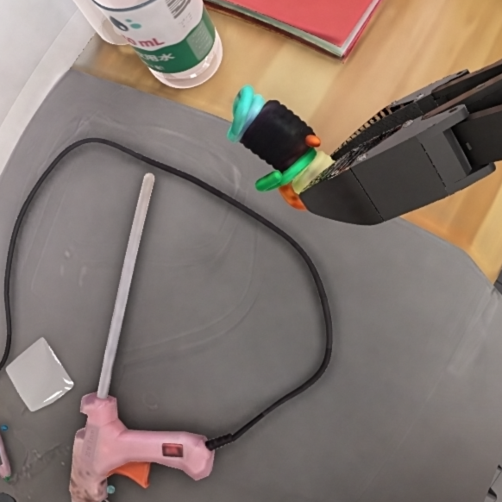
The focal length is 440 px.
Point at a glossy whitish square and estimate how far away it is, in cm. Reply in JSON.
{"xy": [32, 381], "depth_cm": 35.3}
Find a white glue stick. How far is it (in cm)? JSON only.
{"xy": [118, 315], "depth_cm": 32.2}
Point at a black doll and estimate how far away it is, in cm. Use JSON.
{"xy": [255, 121], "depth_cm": 19.8}
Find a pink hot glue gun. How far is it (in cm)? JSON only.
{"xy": [90, 467], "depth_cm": 32.1}
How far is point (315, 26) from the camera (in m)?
0.295
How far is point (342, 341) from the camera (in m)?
0.296
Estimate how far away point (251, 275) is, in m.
0.311
